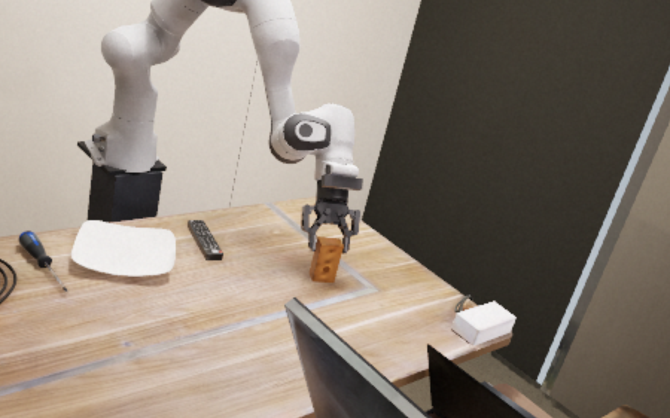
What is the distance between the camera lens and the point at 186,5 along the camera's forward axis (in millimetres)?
1808

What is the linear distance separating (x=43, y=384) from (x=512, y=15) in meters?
2.364

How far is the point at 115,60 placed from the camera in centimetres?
183.8

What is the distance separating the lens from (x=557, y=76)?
112.19 inches

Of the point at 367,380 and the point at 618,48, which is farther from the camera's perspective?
the point at 618,48

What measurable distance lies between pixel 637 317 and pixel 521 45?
1.147m

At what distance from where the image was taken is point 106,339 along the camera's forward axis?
136.9 cm

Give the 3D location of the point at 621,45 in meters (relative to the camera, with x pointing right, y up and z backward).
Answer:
(1.032, 0.590, -2.645)

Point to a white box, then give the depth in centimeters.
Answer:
(498,320), 166.1 centimeters

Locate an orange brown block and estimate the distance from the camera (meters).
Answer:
(329, 259), 1.706 meters

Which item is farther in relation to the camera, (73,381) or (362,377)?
(73,381)

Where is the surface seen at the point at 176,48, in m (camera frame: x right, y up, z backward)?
(-0.417, 0.423, -1.963)

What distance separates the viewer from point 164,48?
76.22 inches

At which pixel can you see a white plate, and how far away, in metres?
(154, 259), 1.643 metres

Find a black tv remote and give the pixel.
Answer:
[207,250]

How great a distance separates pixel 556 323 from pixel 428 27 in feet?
4.596

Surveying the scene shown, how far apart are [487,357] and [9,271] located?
226.4 centimetres

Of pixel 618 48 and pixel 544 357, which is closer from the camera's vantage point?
pixel 618 48

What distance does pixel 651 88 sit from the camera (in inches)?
101.64

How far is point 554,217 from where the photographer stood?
9.616 ft

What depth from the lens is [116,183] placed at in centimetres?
200.2
